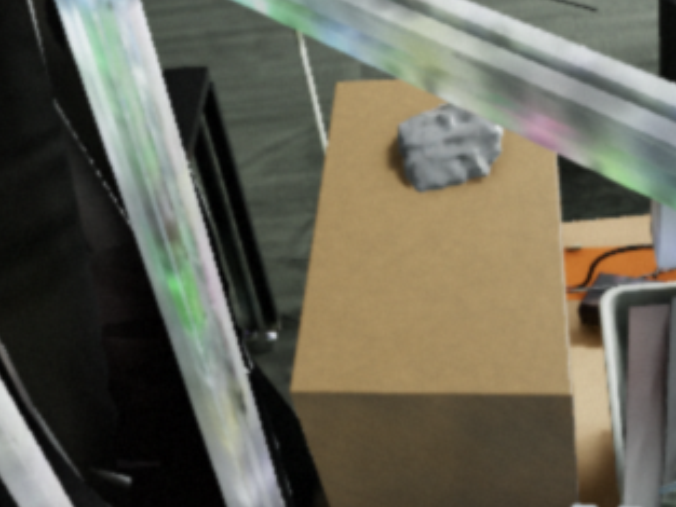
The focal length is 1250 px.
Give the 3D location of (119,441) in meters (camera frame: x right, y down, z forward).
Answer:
(-0.244, 0.209, 1.413)

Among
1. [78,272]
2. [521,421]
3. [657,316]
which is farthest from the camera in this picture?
[657,316]

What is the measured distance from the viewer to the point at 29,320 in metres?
1.12

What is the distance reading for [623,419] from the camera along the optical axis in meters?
1.16

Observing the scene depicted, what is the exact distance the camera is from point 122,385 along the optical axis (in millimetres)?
1368

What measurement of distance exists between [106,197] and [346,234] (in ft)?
0.85

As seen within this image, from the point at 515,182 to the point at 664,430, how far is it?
0.26m

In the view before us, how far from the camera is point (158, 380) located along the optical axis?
4.585 ft

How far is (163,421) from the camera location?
143.7 cm

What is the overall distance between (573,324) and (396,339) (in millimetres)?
450

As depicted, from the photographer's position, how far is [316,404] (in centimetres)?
102.2

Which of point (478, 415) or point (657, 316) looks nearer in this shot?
point (478, 415)

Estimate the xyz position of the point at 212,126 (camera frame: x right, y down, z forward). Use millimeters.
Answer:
(-239, -243, 2367)

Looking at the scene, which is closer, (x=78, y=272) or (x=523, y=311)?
(x=523, y=311)

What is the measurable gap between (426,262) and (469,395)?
0.505ft

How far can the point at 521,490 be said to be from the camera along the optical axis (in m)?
1.07

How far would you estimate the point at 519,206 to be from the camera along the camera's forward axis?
3.711ft

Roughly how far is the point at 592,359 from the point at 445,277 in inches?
14.74

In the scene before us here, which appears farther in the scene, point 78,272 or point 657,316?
point 657,316

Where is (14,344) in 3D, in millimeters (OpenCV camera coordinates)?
(-289, 80, 1120)

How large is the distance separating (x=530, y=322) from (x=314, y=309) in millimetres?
185

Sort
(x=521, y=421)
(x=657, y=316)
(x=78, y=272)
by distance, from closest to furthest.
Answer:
(x=521, y=421)
(x=78, y=272)
(x=657, y=316)

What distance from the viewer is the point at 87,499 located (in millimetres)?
1221
